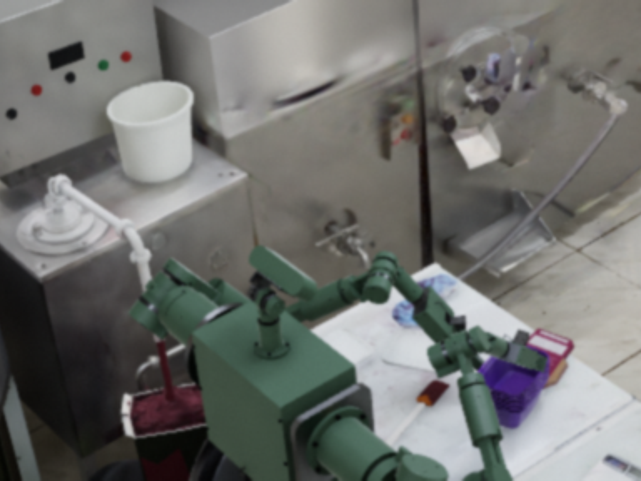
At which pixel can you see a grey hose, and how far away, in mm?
(580,161), 5111 mm

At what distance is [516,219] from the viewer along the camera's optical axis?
523.1 centimetres

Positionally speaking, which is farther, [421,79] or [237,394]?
[421,79]

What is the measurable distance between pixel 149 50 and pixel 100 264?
2.011 ft

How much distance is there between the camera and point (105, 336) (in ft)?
13.937

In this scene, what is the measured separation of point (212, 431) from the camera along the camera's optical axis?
323.0 cm

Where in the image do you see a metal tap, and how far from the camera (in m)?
(351, 239), 4.677 m

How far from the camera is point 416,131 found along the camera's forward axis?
190.14 inches

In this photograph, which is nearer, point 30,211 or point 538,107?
point 30,211

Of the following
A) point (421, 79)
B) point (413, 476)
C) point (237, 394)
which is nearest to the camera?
point (413, 476)

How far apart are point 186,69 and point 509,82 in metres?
1.114

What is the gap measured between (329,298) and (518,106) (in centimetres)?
179.1

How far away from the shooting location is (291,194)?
460.7cm

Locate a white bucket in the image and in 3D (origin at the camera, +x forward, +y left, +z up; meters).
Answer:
(141, 127), at (4.172, 0.470, 0.295)

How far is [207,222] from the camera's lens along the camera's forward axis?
14.144 ft

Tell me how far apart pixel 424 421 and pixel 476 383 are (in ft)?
1.461

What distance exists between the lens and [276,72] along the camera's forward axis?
4.372m

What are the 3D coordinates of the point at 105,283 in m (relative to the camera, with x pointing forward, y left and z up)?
(4.168, 0.561, -0.111)

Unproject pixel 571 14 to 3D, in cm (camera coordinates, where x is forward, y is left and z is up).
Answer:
(507.8, -79.9, 71.9)

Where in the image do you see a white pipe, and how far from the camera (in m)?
(126, 226), 3.839 m

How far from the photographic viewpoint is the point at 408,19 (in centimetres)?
460.5

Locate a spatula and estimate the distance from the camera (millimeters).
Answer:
(429, 396), 3692 millimeters
